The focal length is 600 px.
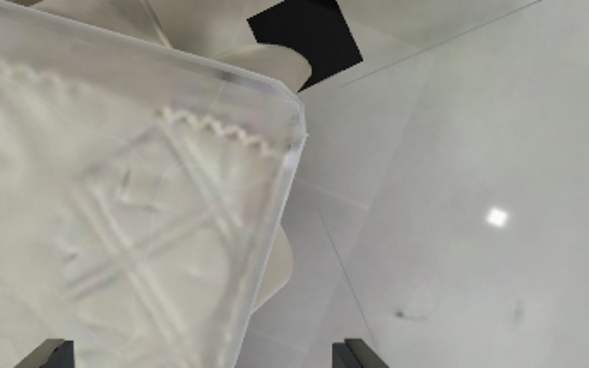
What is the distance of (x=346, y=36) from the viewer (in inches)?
25.75

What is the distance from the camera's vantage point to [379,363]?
12.8 cm

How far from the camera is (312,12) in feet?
2.120

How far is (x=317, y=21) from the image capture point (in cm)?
64.8
